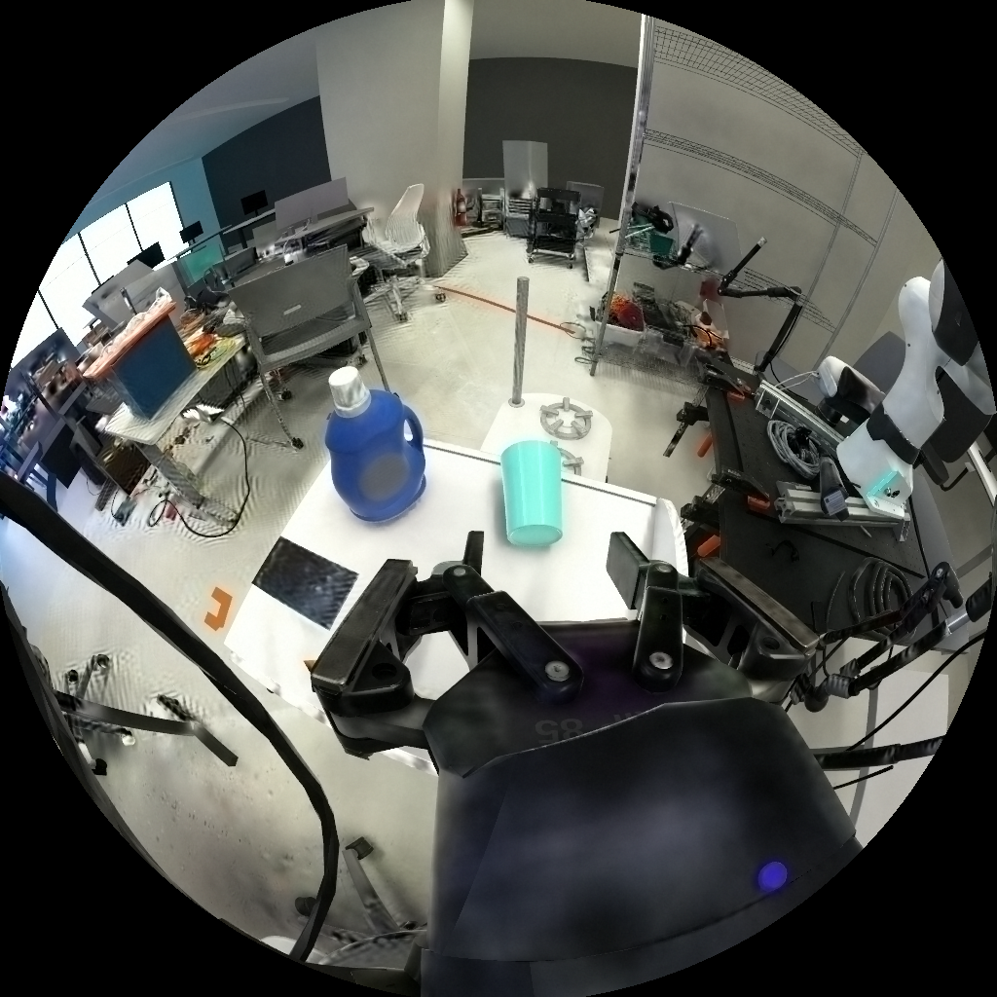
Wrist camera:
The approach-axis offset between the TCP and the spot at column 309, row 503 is 4 in.
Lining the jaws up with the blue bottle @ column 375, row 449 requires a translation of 4 in to the left and 2 in up.
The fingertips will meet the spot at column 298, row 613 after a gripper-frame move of 7 in to the left, 3 in down and 1 in forward.
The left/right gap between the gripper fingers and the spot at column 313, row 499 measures 7 in to the left.
